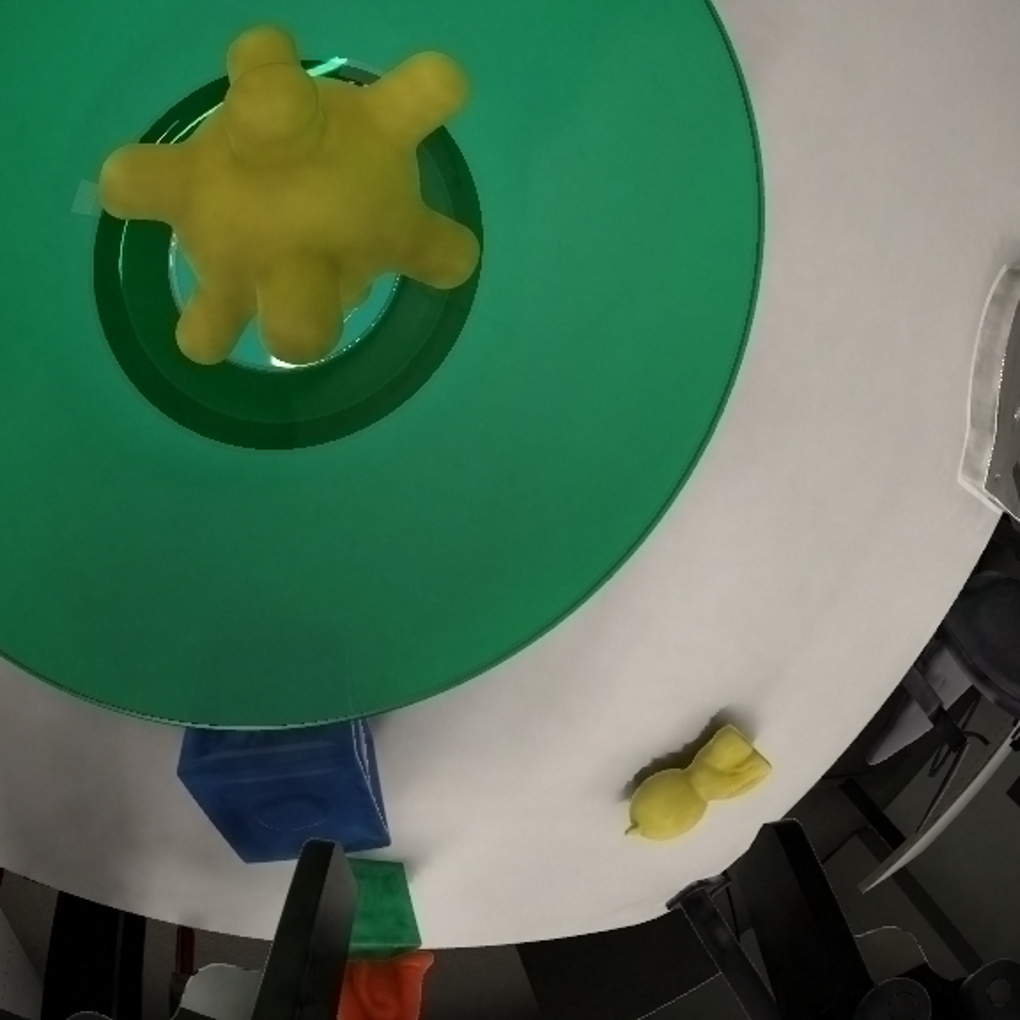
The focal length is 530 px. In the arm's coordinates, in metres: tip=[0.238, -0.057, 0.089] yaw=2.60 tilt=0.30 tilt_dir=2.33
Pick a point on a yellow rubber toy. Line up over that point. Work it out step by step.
Yellow rubber toy: pixel (728, 771)
Spot straight below the gripper: (448, 573)
Gap right in the picture ≈ 0.140 m
Gap up in the picture ≈ -0.142 m
Picture right, in the arm's axes = (cos(yaw), sin(yaw)) = (cos(2.60), sin(2.60)) = (-0.857, 0.516)
Picture up, in the arm's axes = (-sin(yaw), cos(yaw)) = (-0.516, -0.857)
Move = gap right · picture right + gap up · picture up = 0.140 · (-0.857, 0.516) + (-0.142) · (-0.516, -0.857) = (-0.047, 0.194) m
Goal = tip + move = (0.238, -0.057) + (-0.047, 0.194) = (0.191, 0.137) m
Distance to move = √((-0.047)² + 0.194²) = 0.200 m
Already lined up (within 0.02 m)? 0.200 ≥ 0.02, so no
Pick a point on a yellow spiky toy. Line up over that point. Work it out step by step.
Yellow spiky toy: pixel (300, 245)
Spot straight below the gripper: (448, 573)
Gap right in the picture ≈ -0.033 m
Gap up in the picture ≈ 0.101 m
Picture right, in the arm's axes = (cos(yaw), sin(yaw)) = (cos(2.60), sin(2.60)) = (-0.857, 0.516)
Picture up, in the arm's axes = (-sin(yaw), cos(yaw)) = (-0.516, -0.857)
Move = gap right · picture right + gap up · picture up = -0.033 · (-0.857, 0.516) + 0.101 · (-0.516, -0.857) = (-0.024, -0.104) m
Goal = tip + move = (0.238, -0.057) + (-0.024, -0.104) = (0.214, -0.161) m
Distance to move = √((-0.024)² + (-0.104)²) = 0.107 m
Already lined up (within 0.02 m)? 0.107 ≥ 0.02, so no
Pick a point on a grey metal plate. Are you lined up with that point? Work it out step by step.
Grey metal plate: pixel (1015, 447)
Spot straight below the gripper: (448, 573)
Gap right in the picture ≈ 0.385 m
Gap up in the picture ≈ 0.030 m
Picture right, in the arm's axes = (cos(yaw), sin(yaw)) = (cos(2.60), sin(2.60)) = (-0.857, 0.516)
Picture up, in the arm's axes = (-sin(yaw), cos(yaw)) = (-0.516, -0.857)
Move = gap right · picture right + gap up · picture up = 0.385 · (-0.857, 0.516) + 0.030 · (-0.516, -0.857) = (-0.345, 0.173) m
Goal = tip + move = (0.238, -0.057) + (-0.345, 0.173) = (-0.107, 0.116) m
Distance to move = √((-0.345)² + 0.173²) = 0.386 m
Lined up (within 0.02 m)? 0.386 ≥ 0.02, so no
